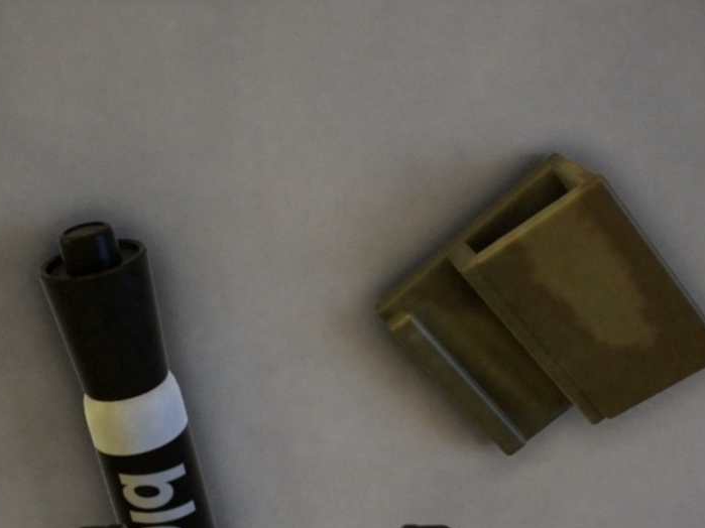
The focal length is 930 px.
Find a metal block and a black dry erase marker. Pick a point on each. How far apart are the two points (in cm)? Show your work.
Metal block: pixel (601, 319), depth ≈ 15.9 cm
Black dry erase marker: pixel (155, 493), depth ≈ 16.3 cm
Gap in the image plane ≈ 8.3 cm
Depth gap = 16.3 - 15.9 = 0.4 cm
Straight-line distance = √(gap in the image plane² + depth gap²) = √(8.3² + 0.4²) = 8.3 cm
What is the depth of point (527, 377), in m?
0.18
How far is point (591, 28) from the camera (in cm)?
15.5
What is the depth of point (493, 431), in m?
0.18
